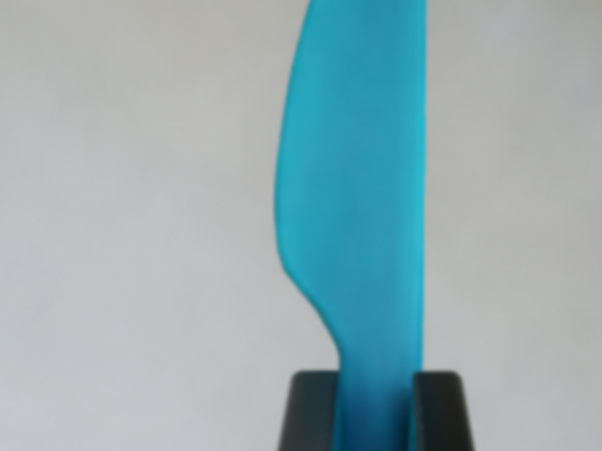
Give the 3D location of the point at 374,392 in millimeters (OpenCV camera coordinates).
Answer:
(11, 24, 115)

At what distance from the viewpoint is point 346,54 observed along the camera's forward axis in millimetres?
128

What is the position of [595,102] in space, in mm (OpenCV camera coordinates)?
(95, -39, 255)

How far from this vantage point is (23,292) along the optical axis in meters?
0.264

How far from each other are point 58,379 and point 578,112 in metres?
0.186

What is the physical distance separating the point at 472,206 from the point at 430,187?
15 millimetres

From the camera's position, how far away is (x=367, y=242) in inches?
4.77

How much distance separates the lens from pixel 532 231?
0.250 meters

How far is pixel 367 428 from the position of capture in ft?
0.373

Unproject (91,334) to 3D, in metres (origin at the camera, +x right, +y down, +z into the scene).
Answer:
(-0.066, 0.035, 0.259)

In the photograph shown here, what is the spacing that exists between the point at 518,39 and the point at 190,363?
148mm

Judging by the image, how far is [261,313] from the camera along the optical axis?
0.255m

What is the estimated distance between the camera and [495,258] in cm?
25.0

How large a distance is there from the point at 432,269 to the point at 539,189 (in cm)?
4.3

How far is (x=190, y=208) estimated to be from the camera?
26.3 centimetres

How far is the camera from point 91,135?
0.271 meters
